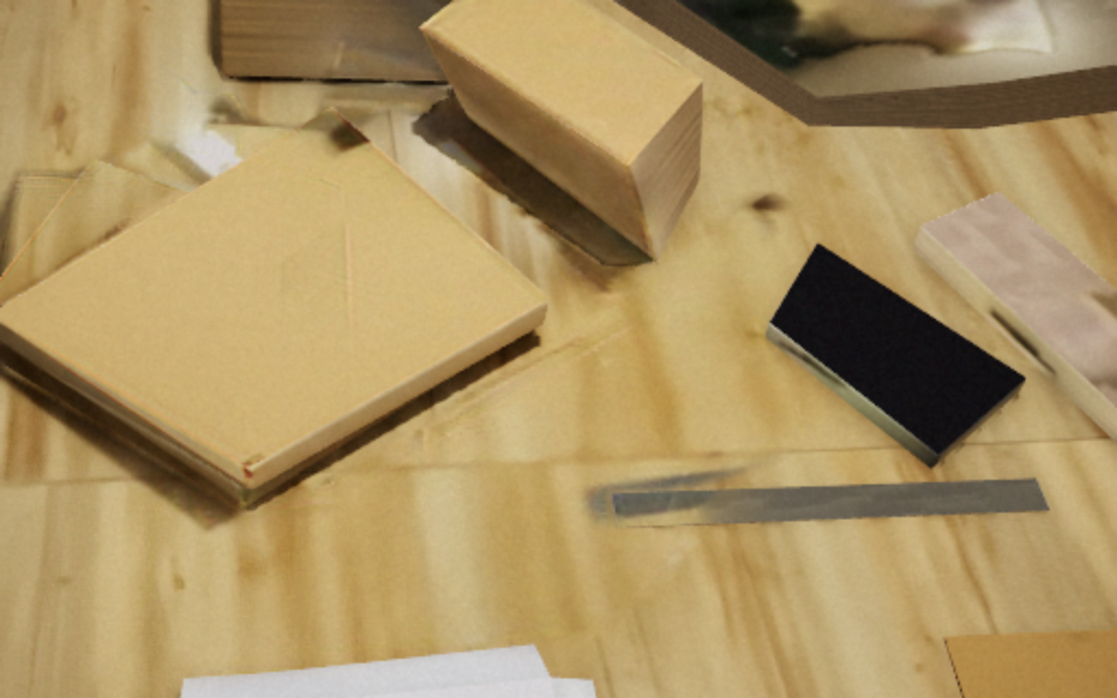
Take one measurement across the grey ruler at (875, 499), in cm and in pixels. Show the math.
Actual size: about 27.0 cm
Endpoints: (613, 510), (1042, 493)
Size in pixels = sqrt((1042 - 613)^2 + (510 - 493)^2) = 429 px
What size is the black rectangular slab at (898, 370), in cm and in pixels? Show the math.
Actual size: about 15.1 cm
Endpoints: (784, 296), (982, 425)
Size in pixels = sqrt((982 - 784)^2 + (425 - 296)^2) = 236 px
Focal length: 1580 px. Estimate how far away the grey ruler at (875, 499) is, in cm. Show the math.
Distance = focal length * actual size / size in pixels = 1580 * 27.0 / 429 = 99.4 cm
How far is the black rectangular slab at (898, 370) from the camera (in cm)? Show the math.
Distance = focal length * actual size / size in pixels = 1580 * 15.1 / 236 = 101.1 cm
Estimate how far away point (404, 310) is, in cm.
94.3
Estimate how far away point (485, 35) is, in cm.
104.7
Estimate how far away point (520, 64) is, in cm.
103.1
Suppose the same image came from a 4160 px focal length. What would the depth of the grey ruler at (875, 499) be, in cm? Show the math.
Distance = focal length * actual size / size in pixels = 4160 * 27.0 / 429 = 261.8 cm
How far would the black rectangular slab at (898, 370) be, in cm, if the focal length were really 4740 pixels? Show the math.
Distance = focal length * actual size / size in pixels = 4740 * 15.1 / 236 = 303.3 cm
